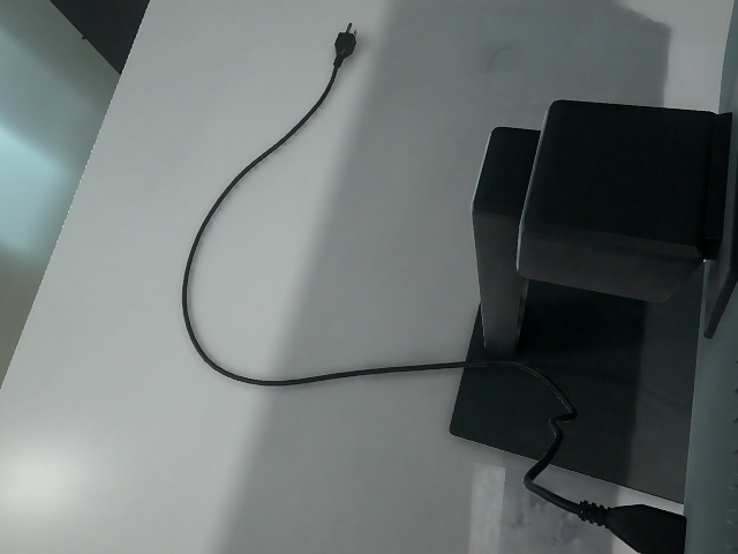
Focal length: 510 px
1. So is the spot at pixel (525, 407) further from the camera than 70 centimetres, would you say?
no
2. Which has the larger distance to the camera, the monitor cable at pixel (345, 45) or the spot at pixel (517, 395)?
the monitor cable at pixel (345, 45)
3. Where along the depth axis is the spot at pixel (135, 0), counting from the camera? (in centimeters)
117.9 centimetres
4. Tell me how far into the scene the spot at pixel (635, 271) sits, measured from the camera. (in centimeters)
22.7 centimetres
